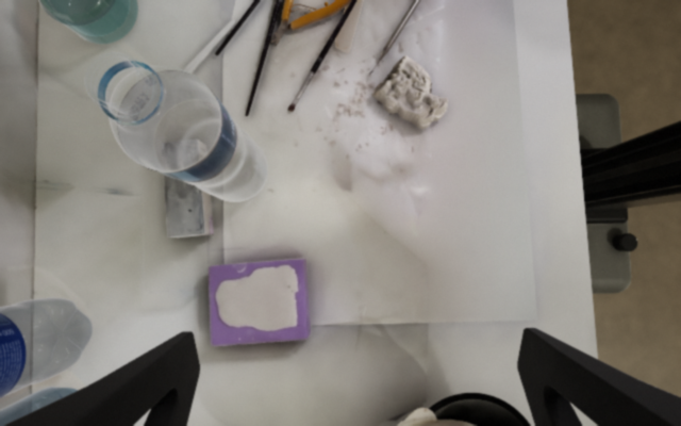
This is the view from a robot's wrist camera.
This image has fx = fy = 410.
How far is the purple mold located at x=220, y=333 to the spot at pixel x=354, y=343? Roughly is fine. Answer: Roughly 13 cm
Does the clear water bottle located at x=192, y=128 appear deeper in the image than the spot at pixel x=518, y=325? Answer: Nope
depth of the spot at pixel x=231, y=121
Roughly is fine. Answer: Roughly 27 cm
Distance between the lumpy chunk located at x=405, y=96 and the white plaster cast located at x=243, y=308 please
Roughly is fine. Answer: Roughly 25 cm
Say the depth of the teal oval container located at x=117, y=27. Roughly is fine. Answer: Roughly 41 cm
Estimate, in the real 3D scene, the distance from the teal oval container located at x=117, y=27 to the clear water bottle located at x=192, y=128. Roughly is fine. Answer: Roughly 27 cm
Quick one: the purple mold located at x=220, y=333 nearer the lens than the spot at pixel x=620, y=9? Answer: Yep
